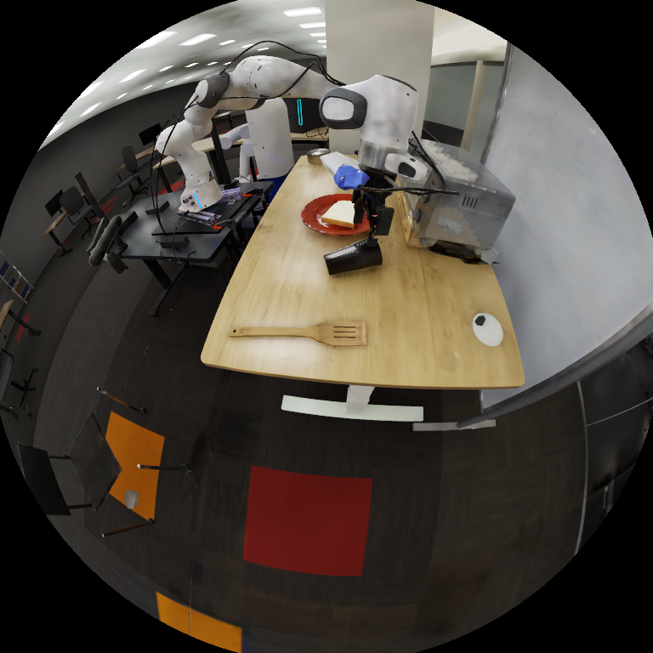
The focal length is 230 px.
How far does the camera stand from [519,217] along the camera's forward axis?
599 mm

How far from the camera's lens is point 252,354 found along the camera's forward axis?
46.7 cm

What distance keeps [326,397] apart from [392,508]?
0.691 m

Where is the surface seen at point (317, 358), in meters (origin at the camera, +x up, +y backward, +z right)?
(-0.063, -0.455, -0.018)

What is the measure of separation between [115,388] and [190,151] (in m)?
1.679

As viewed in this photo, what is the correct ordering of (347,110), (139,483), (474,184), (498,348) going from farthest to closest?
(139,483), (498,348), (474,184), (347,110)

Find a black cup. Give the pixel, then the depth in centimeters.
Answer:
(336, 264), 52.1 centimeters

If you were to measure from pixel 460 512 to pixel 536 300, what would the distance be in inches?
43.34

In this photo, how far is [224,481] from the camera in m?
0.956

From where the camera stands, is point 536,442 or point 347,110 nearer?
point 347,110

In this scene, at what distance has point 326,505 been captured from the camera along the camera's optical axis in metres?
0.903

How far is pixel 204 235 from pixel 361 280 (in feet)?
2.200

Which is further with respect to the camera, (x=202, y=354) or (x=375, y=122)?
(x=202, y=354)

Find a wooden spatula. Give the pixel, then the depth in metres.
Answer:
(327, 331), 0.475 metres

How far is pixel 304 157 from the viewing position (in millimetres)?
1036

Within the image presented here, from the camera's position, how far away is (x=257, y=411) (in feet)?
3.807

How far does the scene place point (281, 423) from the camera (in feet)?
3.699

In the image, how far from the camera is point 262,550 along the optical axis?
2.494ft

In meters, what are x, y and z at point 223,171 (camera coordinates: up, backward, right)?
(0.784, -0.915, -0.522)
